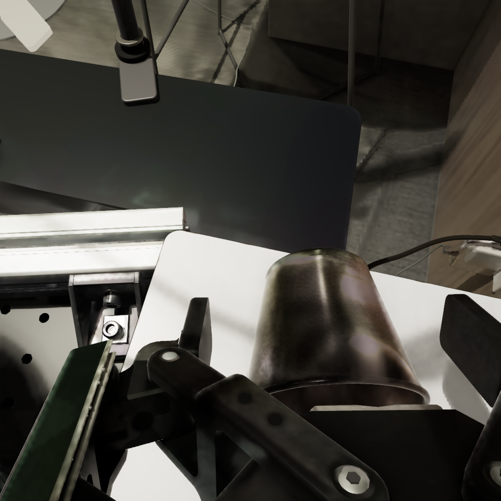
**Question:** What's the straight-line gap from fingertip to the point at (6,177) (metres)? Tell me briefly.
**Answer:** The gap is 0.267 metres.

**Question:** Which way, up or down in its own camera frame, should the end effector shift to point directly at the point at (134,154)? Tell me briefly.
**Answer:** Up.

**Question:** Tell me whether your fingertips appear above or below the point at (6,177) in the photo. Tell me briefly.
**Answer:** In the photo, the fingertips are below the point at (6,177).

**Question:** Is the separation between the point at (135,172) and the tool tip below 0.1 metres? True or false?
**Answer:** False

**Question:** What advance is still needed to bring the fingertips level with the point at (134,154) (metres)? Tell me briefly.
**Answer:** The point at (134,154) is 0.179 metres ahead.

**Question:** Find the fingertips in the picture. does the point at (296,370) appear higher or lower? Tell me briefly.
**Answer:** The point at (296,370) is lower in the picture.

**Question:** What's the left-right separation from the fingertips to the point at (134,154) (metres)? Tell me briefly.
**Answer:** 0.114 metres to the left to line up with the point at (134,154).

